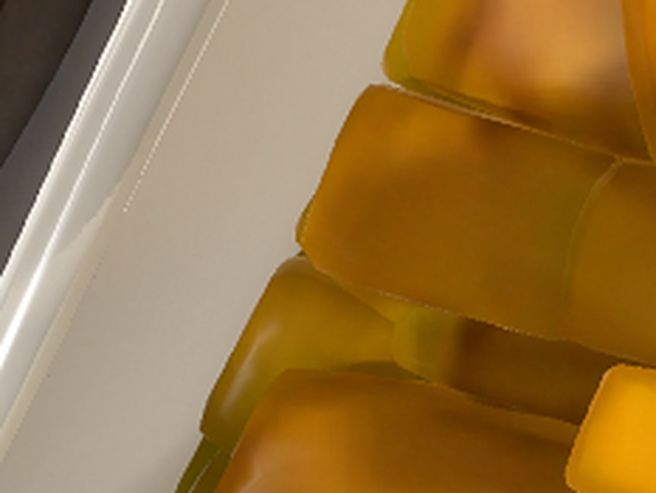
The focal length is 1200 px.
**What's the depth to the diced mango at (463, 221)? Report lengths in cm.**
13.5 cm.

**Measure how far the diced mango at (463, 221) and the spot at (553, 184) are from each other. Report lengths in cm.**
1.1 cm.

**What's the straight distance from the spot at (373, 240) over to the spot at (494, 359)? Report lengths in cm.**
2.3 cm.

